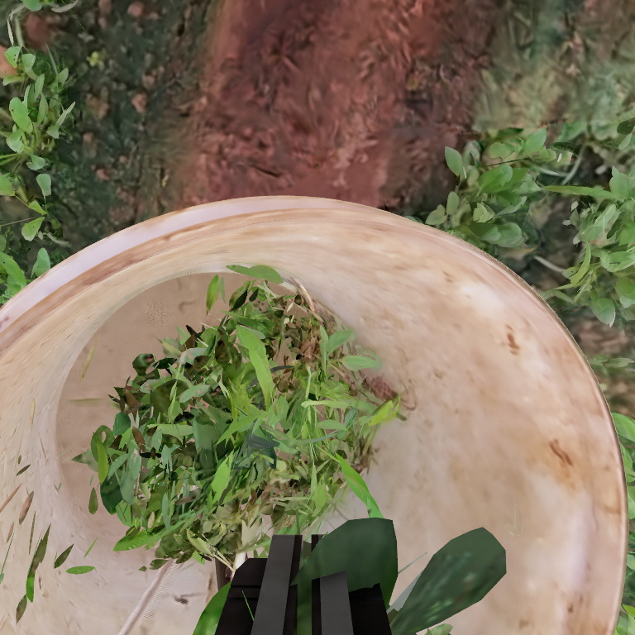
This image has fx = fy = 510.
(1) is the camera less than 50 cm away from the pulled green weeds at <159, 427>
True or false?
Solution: true
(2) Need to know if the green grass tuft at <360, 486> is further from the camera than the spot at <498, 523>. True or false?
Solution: true
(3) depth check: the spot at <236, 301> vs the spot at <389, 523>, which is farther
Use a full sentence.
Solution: For the spot at <236, 301> versus the spot at <389, 523>, the deeper object is the spot at <236, 301>.
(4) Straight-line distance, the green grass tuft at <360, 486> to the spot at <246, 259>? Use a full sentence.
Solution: The actual distance between the green grass tuft at <360, 486> and the spot at <246, 259> is close to 16.9 cm.
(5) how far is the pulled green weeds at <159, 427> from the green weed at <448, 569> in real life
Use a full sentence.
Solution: The distance separating the green weed at <448, 569> and the pulled green weeds at <159, 427> is roughly 26.5 cm.
